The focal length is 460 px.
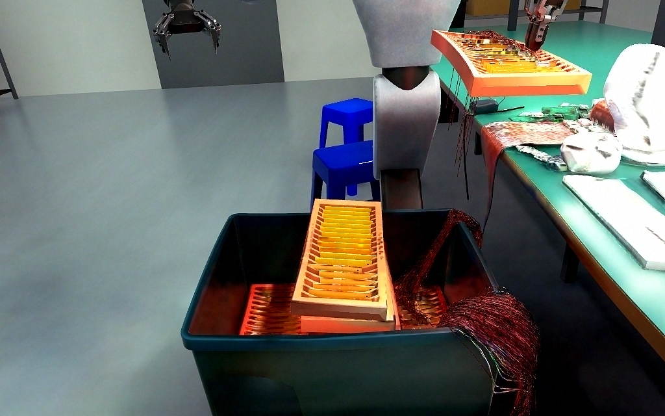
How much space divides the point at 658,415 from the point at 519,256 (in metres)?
0.808

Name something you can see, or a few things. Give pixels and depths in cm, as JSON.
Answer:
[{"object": "orange slotted tray", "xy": [501, 85], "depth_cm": 59.8}, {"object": "white rounded block", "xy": [599, 153], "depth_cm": 76.8}, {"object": "reddish sheet", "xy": [499, 136], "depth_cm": 97.8}]

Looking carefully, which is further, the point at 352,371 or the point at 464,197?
the point at 464,197

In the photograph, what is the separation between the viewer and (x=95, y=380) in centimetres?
147.0

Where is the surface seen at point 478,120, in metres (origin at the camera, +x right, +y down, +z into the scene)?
(0.361, -0.215, 1.126)

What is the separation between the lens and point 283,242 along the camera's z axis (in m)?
1.098

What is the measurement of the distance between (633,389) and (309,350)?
1.118 meters

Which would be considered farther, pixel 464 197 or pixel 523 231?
pixel 464 197

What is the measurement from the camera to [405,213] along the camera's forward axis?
3.473 ft

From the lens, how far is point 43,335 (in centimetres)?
168.4

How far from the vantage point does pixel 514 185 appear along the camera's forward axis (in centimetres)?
259.5

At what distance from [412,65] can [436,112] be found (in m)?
0.133

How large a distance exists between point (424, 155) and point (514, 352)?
0.806 m

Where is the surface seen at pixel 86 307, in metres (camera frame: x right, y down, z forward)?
(-0.983, 0.395, 1.824)

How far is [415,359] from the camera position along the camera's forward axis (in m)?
0.740

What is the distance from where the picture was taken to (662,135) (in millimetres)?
796

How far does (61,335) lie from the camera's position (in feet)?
5.505

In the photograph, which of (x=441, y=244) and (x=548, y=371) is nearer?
(x=441, y=244)
